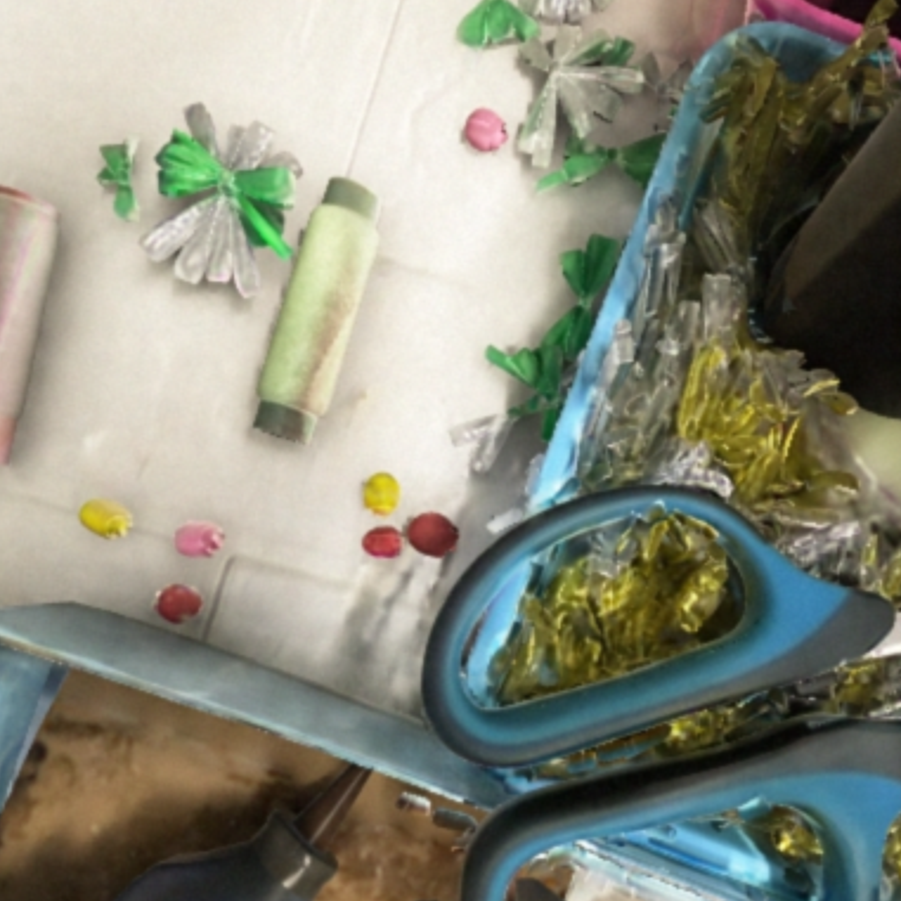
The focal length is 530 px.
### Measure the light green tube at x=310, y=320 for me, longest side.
Approx. 6 cm

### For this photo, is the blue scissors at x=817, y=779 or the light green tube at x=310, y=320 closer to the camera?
The blue scissors

